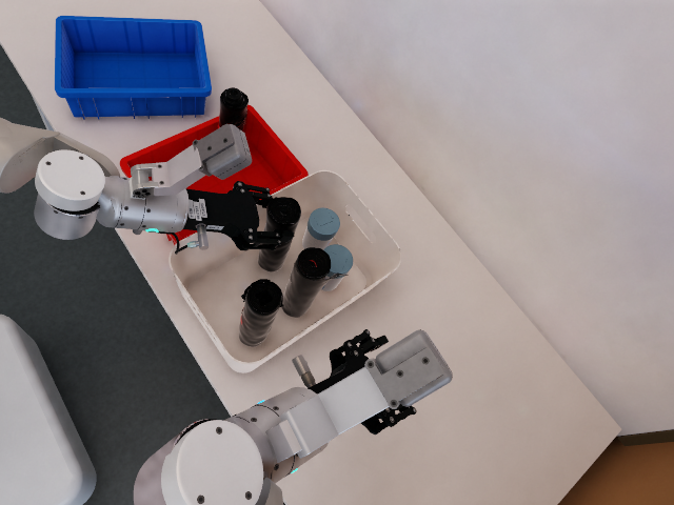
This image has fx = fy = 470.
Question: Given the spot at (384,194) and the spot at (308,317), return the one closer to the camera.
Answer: Looks like the spot at (308,317).

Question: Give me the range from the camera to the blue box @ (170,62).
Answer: Roughly 35.3 inches from the viewpoint.

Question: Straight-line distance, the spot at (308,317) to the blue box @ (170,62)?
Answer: approx 22.1 inches

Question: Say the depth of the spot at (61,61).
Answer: I'd say 29.8 inches.

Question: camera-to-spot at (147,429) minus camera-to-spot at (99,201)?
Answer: Close to 31.4 inches.

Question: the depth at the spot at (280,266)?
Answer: The spot at (280,266) sits about 29.2 inches away.

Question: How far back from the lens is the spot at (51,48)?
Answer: I'd say 33.4 inches.

